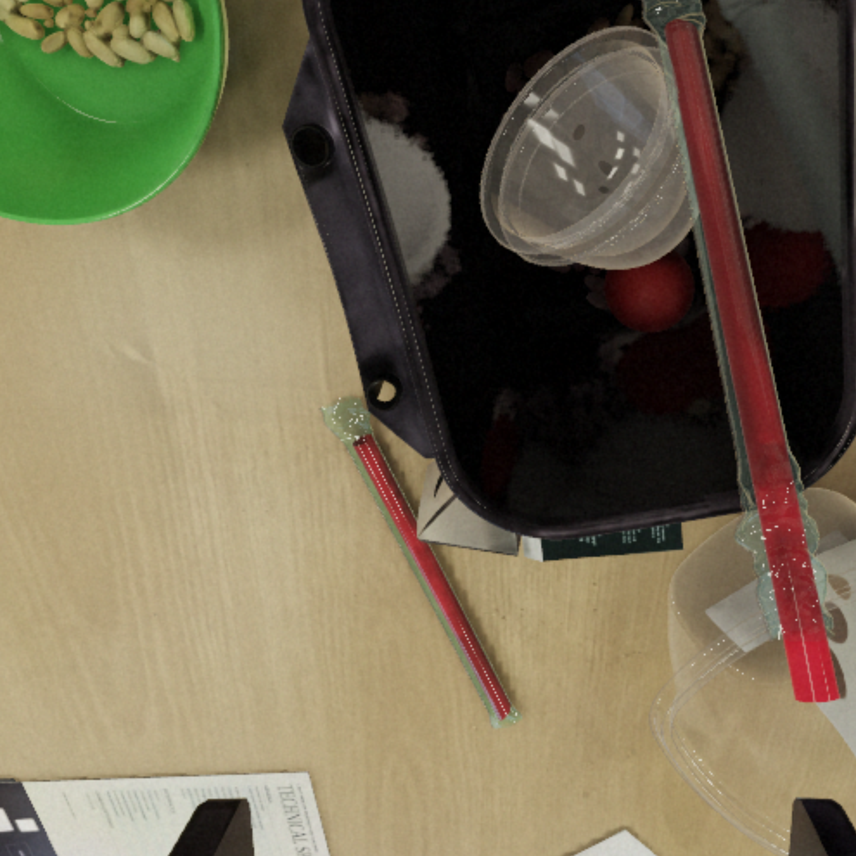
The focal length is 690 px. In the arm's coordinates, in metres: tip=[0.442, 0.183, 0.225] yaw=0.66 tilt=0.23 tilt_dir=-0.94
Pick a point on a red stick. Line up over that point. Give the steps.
Red stick: pixel (400, 517)
Spot straight below the gripper: (528, 327)
Gap right in the image ≈ -0.075 m
Gap up in the image ≈ -0.115 m
Image right, in the arm's axes = (cos(yaw), sin(yaw)) = (cos(0.66), sin(0.66)) = (0.790, 0.613)
Image up, in the arm's axes = (-sin(yaw), cos(yaw)) = (-0.613, 0.790)
Move = gap right × image right + gap up × image up = -0.075 × (0.790, 0.613) + (-0.115) × (-0.613, 0.790) = (0.011, -0.137) m
Target = tip + move = (0.442, 0.183) + (0.011, -0.137) = (0.453, 0.046) m
Distance to move = √(0.011² + (-0.137)²) = 0.137 m
Lined up before the move (within 0.02 m)? 0.137 ≥ 0.02, so no
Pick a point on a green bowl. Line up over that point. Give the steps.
Green bowl: pixel (75, 137)
Spot straight below the gripper: (528, 327)
Gap right in the image ≈ -0.207 m
Gap up in the image ≈ 0.094 m
Image right, in the arm's axes = (cos(yaw), sin(yaw)) = (cos(0.66), sin(0.66)) = (0.790, 0.613)
Image up, in the arm's axes = (-sin(yaw), cos(yaw)) = (-0.613, 0.790)
Move = gap right × image right + gap up × image up = -0.207 × (0.790, 0.613) + 0.094 × (-0.613, 0.790) = (-0.221, -0.053) m
Target = tip + move = (0.442, 0.183) + (-0.221, -0.053) = (0.221, 0.130) m
Distance to move = √((-0.221)² + (-0.053)²) = 0.227 m
Lined up before the move (within 0.02 m)? 0.227 ≥ 0.02, so no
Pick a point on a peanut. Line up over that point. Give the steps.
Peanut: pixel (139, 25)
Spot straight below the gripper: (528, 327)
Gap right in the image ≈ -0.169 m
Gap up in the image ≈ 0.140 m
Image right, in the arm's axes = (cos(yaw), sin(yaw)) = (cos(0.66), sin(0.66)) = (0.790, 0.613)
Image up, in the arm's axes = (-sin(yaw), cos(yaw)) = (-0.613, 0.790)
Move = gap right × image right + gap up × image up = -0.169 × (0.790, 0.613) + 0.140 × (-0.613, 0.790) = (-0.219, 0.007) m
Target = tip + move = (0.442, 0.183) + (-0.219, 0.007) = (0.223, 0.190) m
Distance to move = √((-0.219)² + 0.007²) = 0.219 m
Lined up before the move (within 0.02 m)? 0.219 ≥ 0.02, so no
